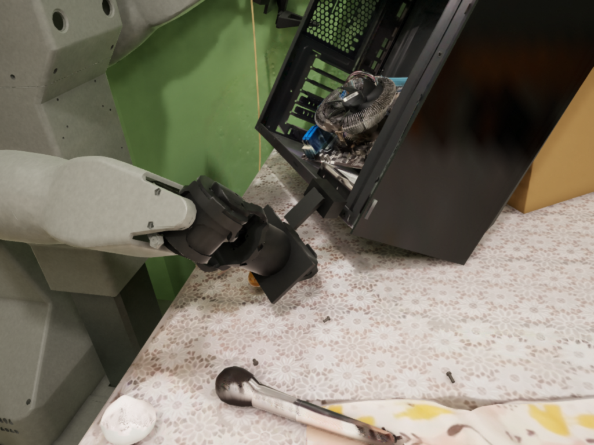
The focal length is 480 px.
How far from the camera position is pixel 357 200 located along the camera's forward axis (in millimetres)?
544

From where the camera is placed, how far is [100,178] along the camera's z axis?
45.3cm

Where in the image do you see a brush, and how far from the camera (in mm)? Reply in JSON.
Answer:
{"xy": [247, 389], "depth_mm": 458}

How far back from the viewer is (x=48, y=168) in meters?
0.50

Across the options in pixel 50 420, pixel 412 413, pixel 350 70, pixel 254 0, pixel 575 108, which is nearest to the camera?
pixel 412 413

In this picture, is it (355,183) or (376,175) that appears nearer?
(376,175)

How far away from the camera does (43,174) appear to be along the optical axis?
49.3cm

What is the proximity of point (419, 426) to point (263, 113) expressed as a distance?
1.874 ft

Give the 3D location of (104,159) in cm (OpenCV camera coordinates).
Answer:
(-18.4, -6.1, 45.8)

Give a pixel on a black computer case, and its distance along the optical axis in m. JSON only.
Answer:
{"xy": [416, 171], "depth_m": 0.526}

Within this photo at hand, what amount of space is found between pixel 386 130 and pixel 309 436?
1.088 feet

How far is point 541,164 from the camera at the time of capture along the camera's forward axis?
68.2cm

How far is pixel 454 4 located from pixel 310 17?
34.7 centimetres

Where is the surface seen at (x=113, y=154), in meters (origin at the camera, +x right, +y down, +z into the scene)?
(-0.344, -0.128, 0.901)

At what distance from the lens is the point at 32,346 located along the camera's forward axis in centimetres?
102.4

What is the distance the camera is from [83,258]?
35.14 inches

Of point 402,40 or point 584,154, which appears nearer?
point 584,154

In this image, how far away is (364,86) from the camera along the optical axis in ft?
2.28

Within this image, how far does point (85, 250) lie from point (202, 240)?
53.8 cm

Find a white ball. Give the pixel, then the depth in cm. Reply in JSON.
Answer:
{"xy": [133, 419], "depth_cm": 43.2}
